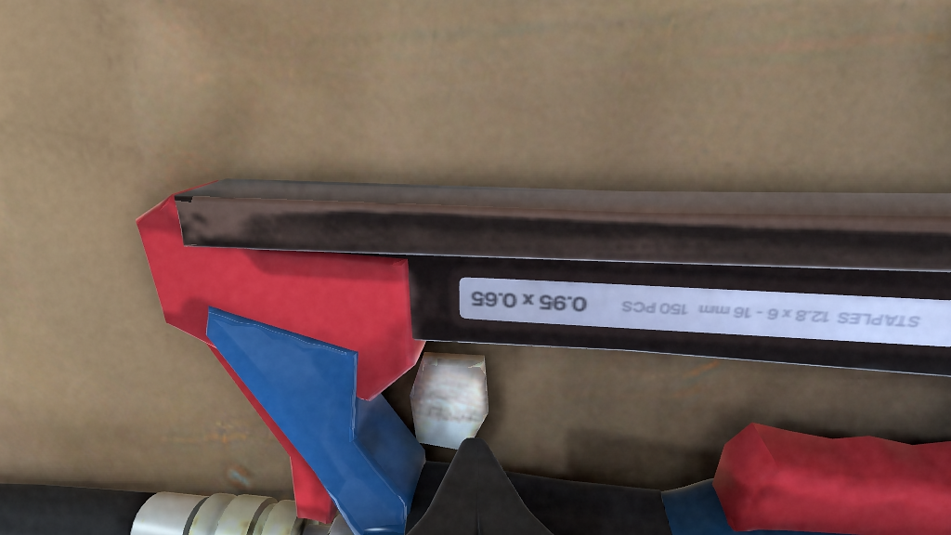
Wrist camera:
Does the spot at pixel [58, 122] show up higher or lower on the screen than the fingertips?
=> Higher.
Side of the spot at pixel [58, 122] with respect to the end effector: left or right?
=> left
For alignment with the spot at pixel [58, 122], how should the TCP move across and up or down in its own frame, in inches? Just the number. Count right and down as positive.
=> -3.5, -2.7
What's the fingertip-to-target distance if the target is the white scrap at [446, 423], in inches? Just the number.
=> 0.7
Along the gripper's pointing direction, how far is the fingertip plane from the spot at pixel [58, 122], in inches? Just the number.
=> 1.2
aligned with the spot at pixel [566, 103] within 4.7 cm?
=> No.
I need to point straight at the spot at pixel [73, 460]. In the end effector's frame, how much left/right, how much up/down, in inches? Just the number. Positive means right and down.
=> -4.5, 1.1
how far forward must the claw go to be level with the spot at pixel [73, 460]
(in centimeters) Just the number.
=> 3.4
